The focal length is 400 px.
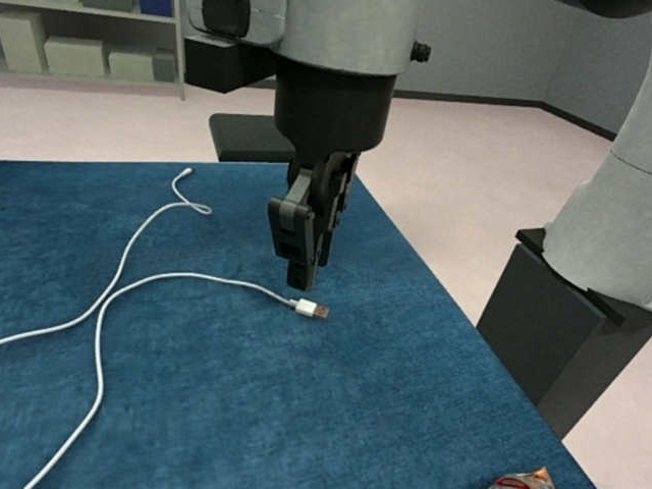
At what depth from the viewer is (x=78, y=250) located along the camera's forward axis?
1.302 feet

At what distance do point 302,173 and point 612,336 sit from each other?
437 millimetres

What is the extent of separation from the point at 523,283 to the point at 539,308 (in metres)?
0.038

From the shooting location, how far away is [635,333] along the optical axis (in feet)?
1.557

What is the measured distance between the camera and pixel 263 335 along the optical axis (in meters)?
0.338

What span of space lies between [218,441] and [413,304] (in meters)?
0.217

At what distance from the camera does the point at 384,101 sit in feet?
0.786

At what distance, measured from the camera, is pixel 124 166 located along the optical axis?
0.547 metres

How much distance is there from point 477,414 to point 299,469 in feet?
0.466

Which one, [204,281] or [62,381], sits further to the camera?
[204,281]

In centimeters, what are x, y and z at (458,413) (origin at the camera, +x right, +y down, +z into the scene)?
(10.2, 12.8, 30.0)

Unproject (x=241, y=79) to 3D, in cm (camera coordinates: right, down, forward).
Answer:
(-5.2, -10.2, 24.9)

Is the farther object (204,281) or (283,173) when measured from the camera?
(283,173)

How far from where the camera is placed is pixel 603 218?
424 millimetres

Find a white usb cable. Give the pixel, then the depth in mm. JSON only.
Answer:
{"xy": [48, 466], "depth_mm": 229}

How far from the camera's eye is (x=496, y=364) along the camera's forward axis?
1.131ft

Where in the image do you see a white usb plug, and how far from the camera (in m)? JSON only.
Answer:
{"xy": [303, 309], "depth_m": 0.360}

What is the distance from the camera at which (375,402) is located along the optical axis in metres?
0.299
